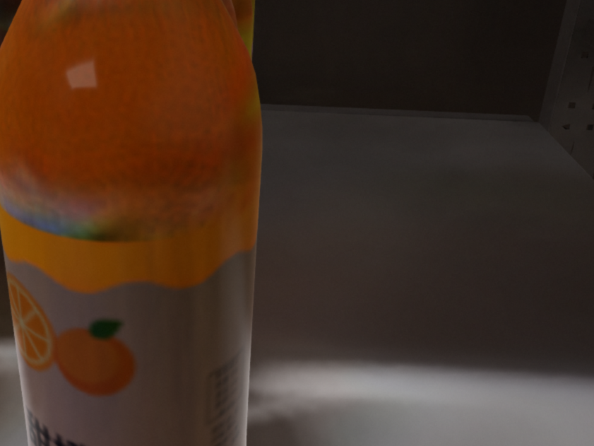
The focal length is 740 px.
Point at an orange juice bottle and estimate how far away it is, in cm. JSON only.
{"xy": [116, 162], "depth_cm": 15.4}
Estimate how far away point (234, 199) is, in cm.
17.1
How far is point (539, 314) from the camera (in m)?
0.373
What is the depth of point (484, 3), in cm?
65.2
